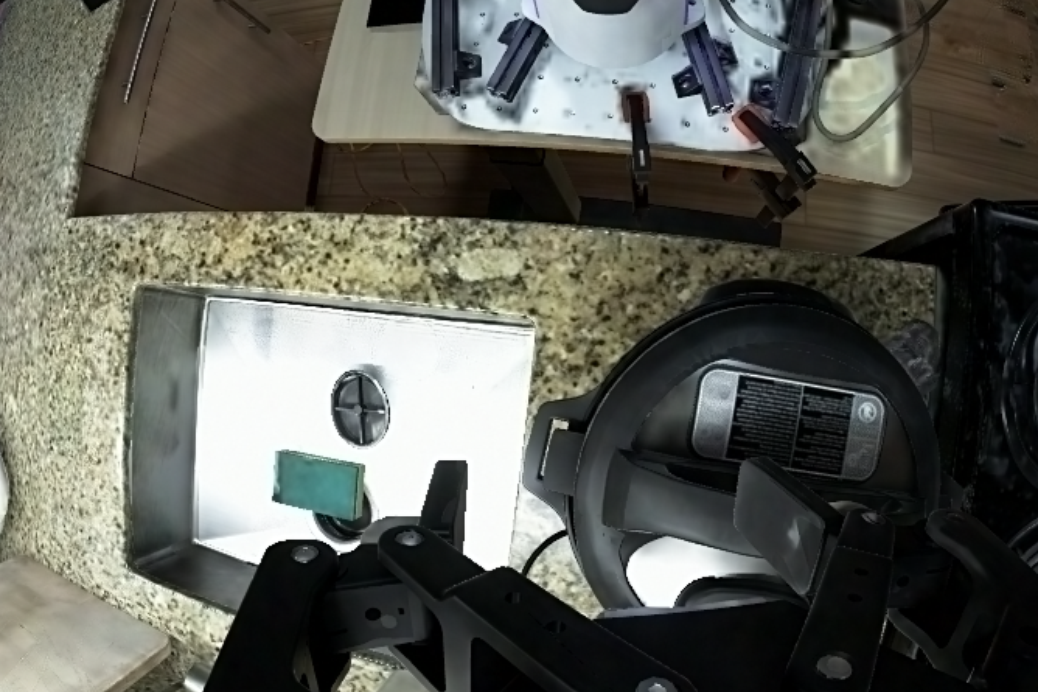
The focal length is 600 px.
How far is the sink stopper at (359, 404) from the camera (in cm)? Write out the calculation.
True size ~ 9.8 cm
Endpoints: (359, 370), (359, 449)
Size in pixels = 449 - 370 = 79 px
Depth = focal length * true size / size in pixels = 600 * 9.8 / 79 = 74.4 cm
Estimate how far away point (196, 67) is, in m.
0.963
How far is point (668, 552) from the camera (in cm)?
30.3
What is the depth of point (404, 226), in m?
0.588
